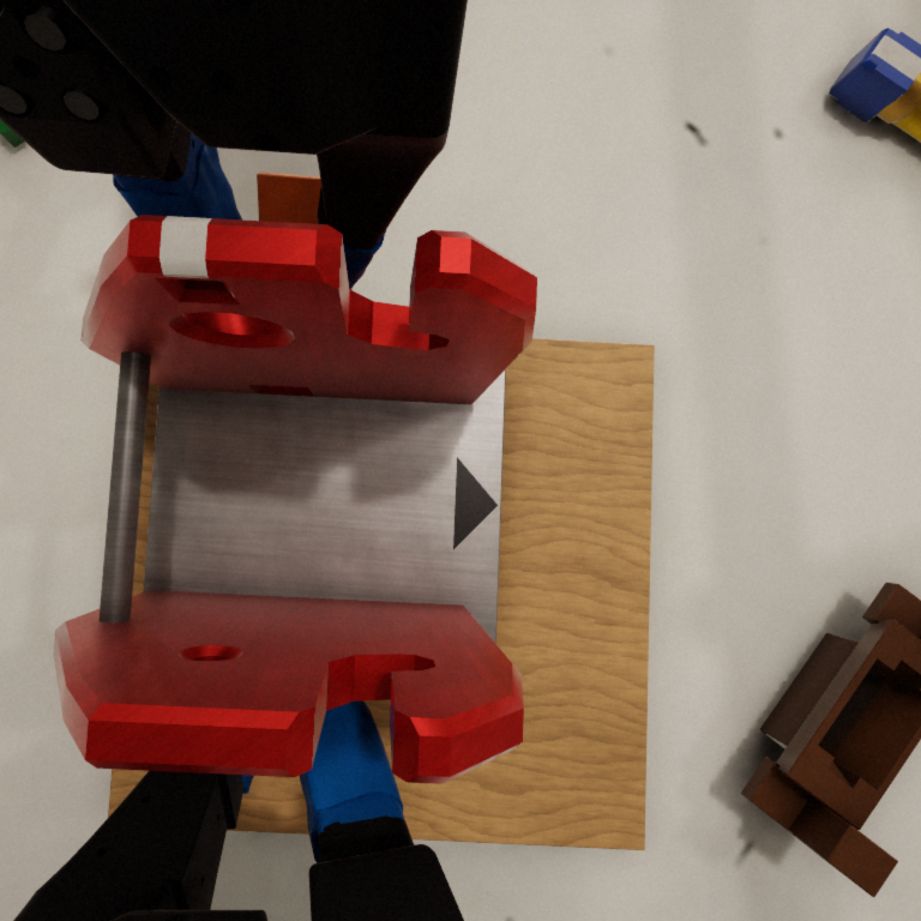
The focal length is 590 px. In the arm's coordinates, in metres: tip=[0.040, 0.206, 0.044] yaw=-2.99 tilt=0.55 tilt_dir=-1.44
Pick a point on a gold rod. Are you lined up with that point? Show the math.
Gold rod: pixel (902, 78)
Where the gripper would land: (350, 632)
Error right in the picture: about 0.181 m
Error up in the picture: about 0.175 m
Picture right, in the arm's axes = (cos(yaw), sin(yaw)) = (cos(-2.99), sin(-2.99)) = (-0.989, -0.151)
Picture up, in the arm's axes = (-sin(yaw), cos(yaw)) = (0.151, -0.989)
Move = error right * picture right + error up * picture up = 0.181 * (-0.989, -0.151) + 0.175 * (0.151, -0.989) = (-0.153, -0.200) m
Goal = tip + move = (0.040, 0.206) + (-0.153, -0.200) = (-0.113, 0.006) m
Distance to move = sqrt((-0.153)^2 + (-0.200)^2) = 0.252 m
Lined up (within 0.02 m)? 0.252 >= 0.02, so no
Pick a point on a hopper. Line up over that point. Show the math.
Hopper: pixel (919, 652)
Where the gripper would land: (350, 632)
Error right in the picture: about 0.167 m
Error up in the picture: about -0.009 m
Picture right, in the arm's axes = (cos(yaw), sin(yaw)) = (cos(-2.99), sin(-2.99)) = (-0.989, -0.151)
Picture up, in the arm's axes = (-sin(yaw), cos(yaw)) = (0.151, -0.989)
Move = error right * picture right + error up * picture up = 0.167 * (-0.989, -0.151) + (-0.009) * (0.151, -0.989) = (-0.167, -0.016) m
Goal = tip + move = (0.040, 0.206) + (-0.167, -0.016) = (-0.127, 0.190) m
Distance to move = sqrt((-0.167)^2 + (-0.016)^2) = 0.168 m
Already lined up (within 0.02 m)? 0.168 >= 0.02, so no
